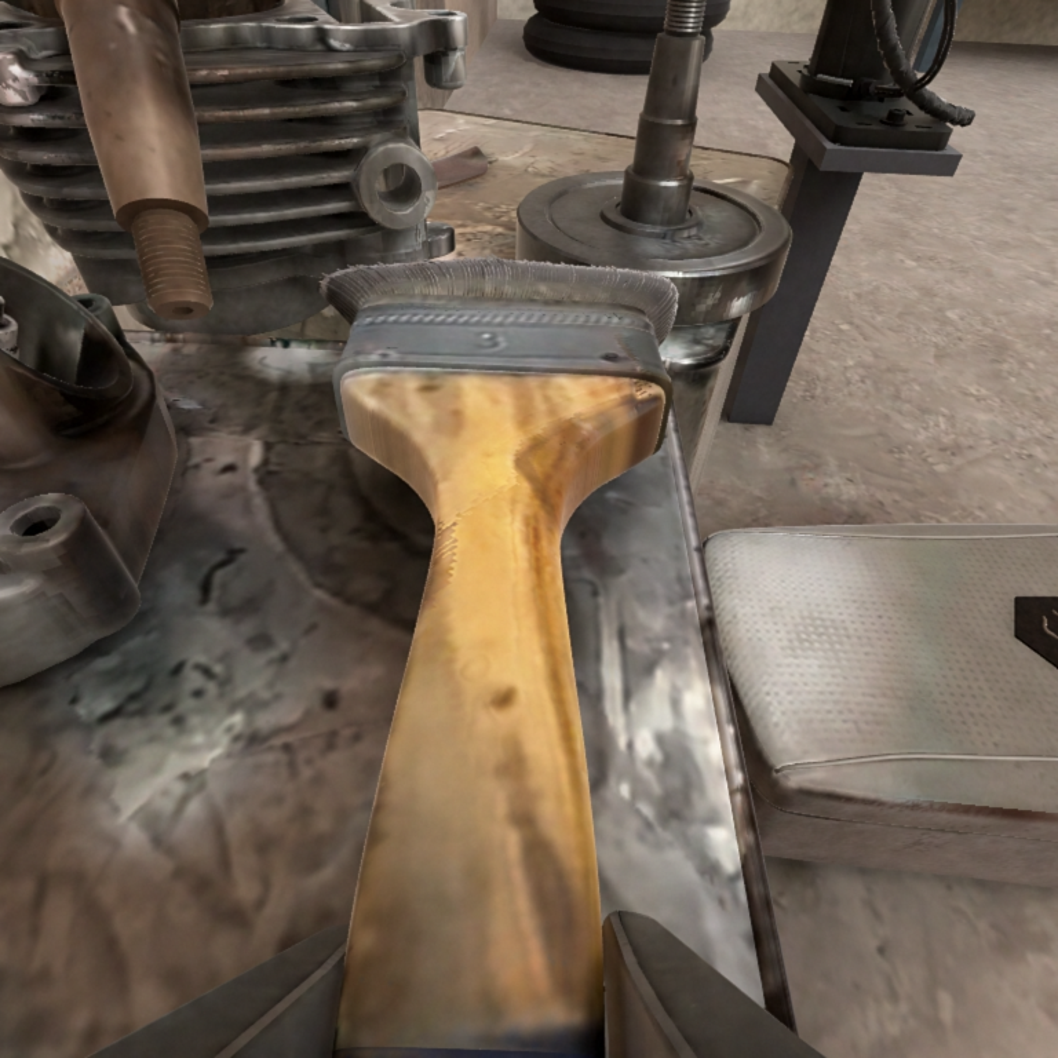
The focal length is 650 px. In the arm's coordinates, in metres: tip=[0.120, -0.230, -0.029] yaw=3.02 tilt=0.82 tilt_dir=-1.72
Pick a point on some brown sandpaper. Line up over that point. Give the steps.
Brown sandpaper: pixel (467, 163)
Going straight down, the gripper lands at: (493, 1020)
Gap right in the image ≈ -0.026 m
Gap up in the image ≈ 0.355 m
Image right, in the arm's axes = (cos(yaw), sin(yaw)) = (cos(3.02), sin(3.02)) = (-0.993, 0.121)
Image up, in the arm's axes = (-sin(yaw), cos(yaw)) = (-0.121, -0.993)
Move = gap right * image right + gap up * image up = -0.026 * (-0.993, 0.121) + 0.355 * (-0.121, -0.993) = (-0.017, -0.356) m
New position = tip + move = (0.120, -0.230) + (-0.017, -0.356) = (0.103, -0.586) m
Distance to move = sqrt((-0.017)^2 + (-0.356)^2) = 0.356 m
Lined up before the move (within 0.02 m)? 0.356 >= 0.02, so no
